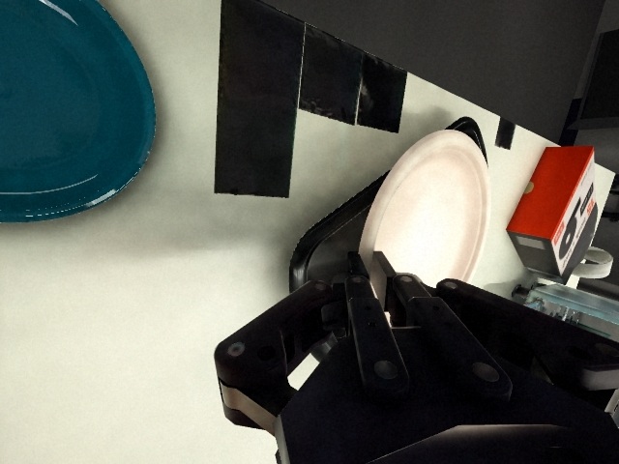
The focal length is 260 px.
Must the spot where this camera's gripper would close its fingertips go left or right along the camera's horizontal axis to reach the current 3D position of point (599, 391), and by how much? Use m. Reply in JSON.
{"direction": "right", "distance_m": 0.048}

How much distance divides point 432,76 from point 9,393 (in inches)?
68.66

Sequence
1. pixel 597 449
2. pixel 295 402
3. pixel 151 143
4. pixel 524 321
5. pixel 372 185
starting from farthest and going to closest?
1. pixel 372 185
2. pixel 151 143
3. pixel 524 321
4. pixel 295 402
5. pixel 597 449

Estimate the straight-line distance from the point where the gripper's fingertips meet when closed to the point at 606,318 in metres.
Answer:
0.50

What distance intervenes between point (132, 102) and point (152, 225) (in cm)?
5.9

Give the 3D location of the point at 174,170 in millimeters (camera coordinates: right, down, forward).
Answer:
(-72, -33, 137)

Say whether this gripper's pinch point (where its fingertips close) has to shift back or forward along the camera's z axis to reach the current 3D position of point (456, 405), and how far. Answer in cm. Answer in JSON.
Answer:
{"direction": "back", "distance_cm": 10.5}

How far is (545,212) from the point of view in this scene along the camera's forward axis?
1.274ft

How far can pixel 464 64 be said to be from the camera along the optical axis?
1.51 metres

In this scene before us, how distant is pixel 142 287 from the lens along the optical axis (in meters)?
0.14

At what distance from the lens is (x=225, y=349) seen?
0.271 ft

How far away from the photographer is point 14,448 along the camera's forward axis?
127mm

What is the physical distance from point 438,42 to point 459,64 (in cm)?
24.0

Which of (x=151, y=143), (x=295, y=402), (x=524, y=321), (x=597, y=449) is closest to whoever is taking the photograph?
(x=597, y=449)

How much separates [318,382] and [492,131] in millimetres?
371

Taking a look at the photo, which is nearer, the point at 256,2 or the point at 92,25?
the point at 92,25

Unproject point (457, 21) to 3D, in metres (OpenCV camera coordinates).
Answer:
(0.798, -1.131, 1.389)

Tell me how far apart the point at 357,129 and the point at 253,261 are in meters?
0.13

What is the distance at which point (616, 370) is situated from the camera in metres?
0.07

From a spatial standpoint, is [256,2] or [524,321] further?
[256,2]

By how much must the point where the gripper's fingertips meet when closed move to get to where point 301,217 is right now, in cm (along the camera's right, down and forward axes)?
(-4.2, -3.2, 2.0)

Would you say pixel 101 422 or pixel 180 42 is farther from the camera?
pixel 101 422

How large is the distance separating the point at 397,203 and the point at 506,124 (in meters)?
0.27

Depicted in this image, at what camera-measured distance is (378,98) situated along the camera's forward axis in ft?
0.67

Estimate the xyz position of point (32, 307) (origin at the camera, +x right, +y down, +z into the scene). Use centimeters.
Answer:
(-12.7, 3.5, 11.8)

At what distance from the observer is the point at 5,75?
9.7cm

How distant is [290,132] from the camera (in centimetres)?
16.9
